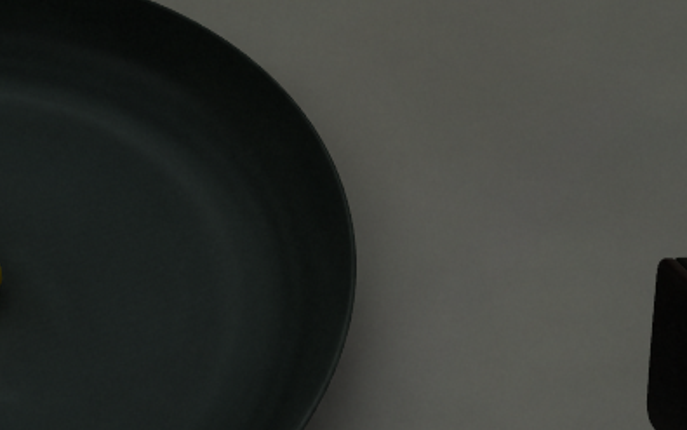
What depth would a depth sensor at the camera report for the spot at pixel 7,425?
(A) 60.7 cm
(B) 33.6 cm
(C) 109.8 cm
(D) 198.5 cm
B
Depth estimate for the spot at pixel 61,356, please.
(A) 35.4 cm
(B) 24.6 cm
A
From the camera, how far is the spot at pixel 18,86?
(A) 42.7 cm
(B) 24.8 cm
A
Depth of the spot at pixel 53,28 from the viewer?
(A) 128.8 cm
(B) 74.6 cm
(C) 43.2 cm
(D) 222.3 cm
C
The spot at pixel 126,126: more than 80 cm from the lens or not?
(A) Yes
(B) No
B
If I'm looking through this camera, how far away is the spot at pixel 51,35?
(A) 43.3 cm
(B) 20.2 cm
A
From where this photo was taken, how far away is the spot at pixel 256,321?
(A) 18.9 cm
(B) 37.1 cm
B
